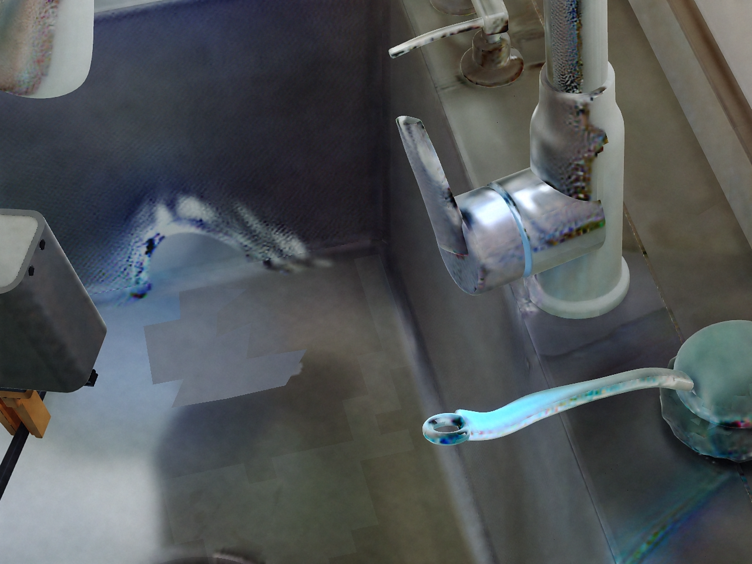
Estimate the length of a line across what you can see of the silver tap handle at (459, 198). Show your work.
Real size ≈ 3.1 cm
Endpoints: (427, 210), (491, 187)
Size in the image = sqrt((491 - 427)^2 + (210 - 187)^2) = 68 px
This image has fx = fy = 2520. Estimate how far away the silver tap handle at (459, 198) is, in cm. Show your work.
Depth = focal length * real size / size in the image = 2520 * 3.1 / 68 = 114.9 cm
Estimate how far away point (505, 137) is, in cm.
130.5
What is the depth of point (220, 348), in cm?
149.6
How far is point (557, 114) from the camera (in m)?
1.13
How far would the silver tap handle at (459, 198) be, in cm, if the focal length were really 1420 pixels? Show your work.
Depth = focal length * real size / size in the image = 1420 * 3.1 / 68 = 64.7 cm
